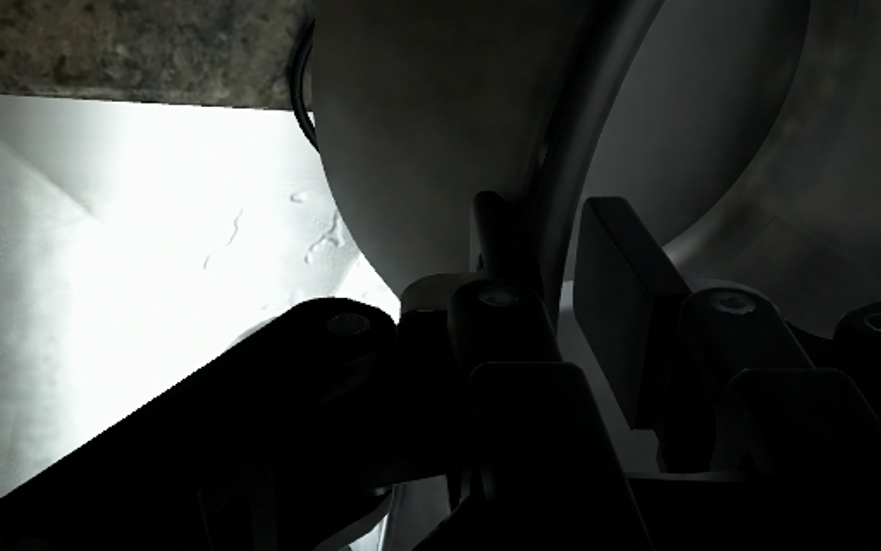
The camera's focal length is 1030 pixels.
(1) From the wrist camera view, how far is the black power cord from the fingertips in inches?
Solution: About 15.1 inches.
